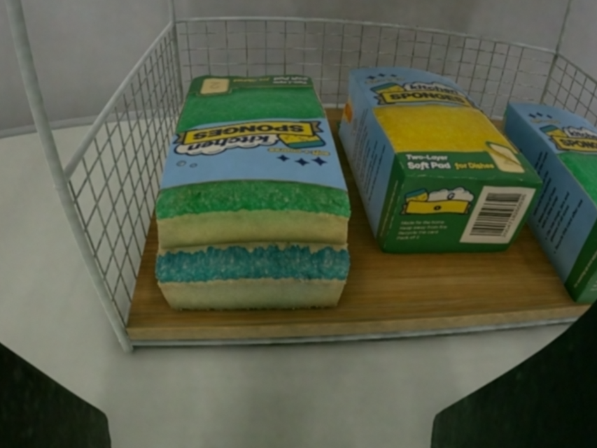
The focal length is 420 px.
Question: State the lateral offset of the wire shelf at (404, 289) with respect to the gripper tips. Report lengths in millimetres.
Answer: right: 58

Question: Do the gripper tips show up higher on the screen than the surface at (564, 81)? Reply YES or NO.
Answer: NO

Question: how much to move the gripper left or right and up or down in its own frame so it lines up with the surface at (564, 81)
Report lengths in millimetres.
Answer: right: 307 and up: 182

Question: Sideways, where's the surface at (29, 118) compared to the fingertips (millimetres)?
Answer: left: 233

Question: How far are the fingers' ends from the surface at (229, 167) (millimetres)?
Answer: 88

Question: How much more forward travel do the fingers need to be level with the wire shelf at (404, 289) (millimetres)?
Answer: 80

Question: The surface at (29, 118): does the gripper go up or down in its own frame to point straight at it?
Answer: up

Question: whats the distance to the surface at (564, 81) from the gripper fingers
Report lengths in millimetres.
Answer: 449

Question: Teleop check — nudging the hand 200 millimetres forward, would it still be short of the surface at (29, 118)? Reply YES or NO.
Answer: YES

